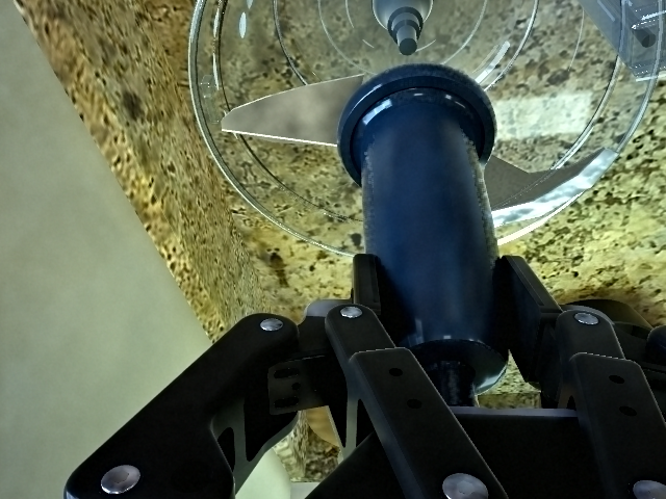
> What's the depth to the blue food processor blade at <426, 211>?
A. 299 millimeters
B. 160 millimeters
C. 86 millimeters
B.
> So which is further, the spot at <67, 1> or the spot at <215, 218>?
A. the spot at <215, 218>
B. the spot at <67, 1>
A.
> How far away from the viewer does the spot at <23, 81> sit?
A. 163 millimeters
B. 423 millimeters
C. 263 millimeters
C.
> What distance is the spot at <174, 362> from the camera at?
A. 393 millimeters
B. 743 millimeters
A.
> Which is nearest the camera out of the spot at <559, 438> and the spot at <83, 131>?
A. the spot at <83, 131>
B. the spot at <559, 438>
B.
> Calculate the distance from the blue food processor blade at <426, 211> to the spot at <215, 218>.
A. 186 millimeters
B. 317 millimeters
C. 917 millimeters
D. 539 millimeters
B.
